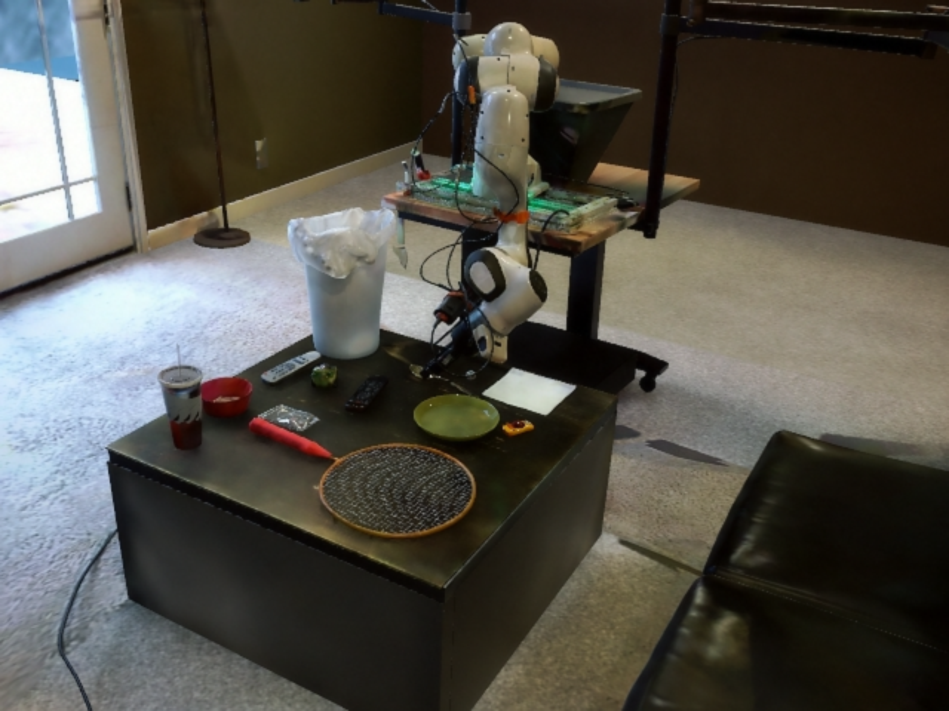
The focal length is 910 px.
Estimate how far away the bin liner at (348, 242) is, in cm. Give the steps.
Real size ≈ 23.8 cm
Edge pixels: (293, 253), (394, 233)
Size in pixels = sqrt((394 - 293)^2 + (253 - 233)^2) = 103 px
Depth = focal length * real size / size in pixels = 910 * 23.8 / 103 = 210.3 cm
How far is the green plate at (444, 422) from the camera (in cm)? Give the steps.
Real size ≈ 18.5 cm
Edge pixels: (414, 417), (499, 417)
Size in pixels = 499 - 414 = 85 px
Depth = focal length * real size / size in pixels = 910 * 18.5 / 85 = 198.1 cm
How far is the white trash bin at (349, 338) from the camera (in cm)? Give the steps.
Real size ≈ 17.4 cm
Edge pixels: (310, 307), (382, 298)
Size in pixels = sqrt((382 - 310)^2 + (307 - 298)^2) = 73 px
Depth = focal length * real size / size in pixels = 910 * 17.4 / 73 = 216.9 cm
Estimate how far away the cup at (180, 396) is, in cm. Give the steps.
Real size ≈ 7.1 cm
Edge pixels: (163, 396), (201, 396)
Size in pixels = 201 - 163 = 38 px
Depth = focal length * real size / size in pixels = 910 * 7.1 / 38 = 170.0 cm
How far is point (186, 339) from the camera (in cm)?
319.2
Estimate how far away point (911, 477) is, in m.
1.886
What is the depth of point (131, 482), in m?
1.837
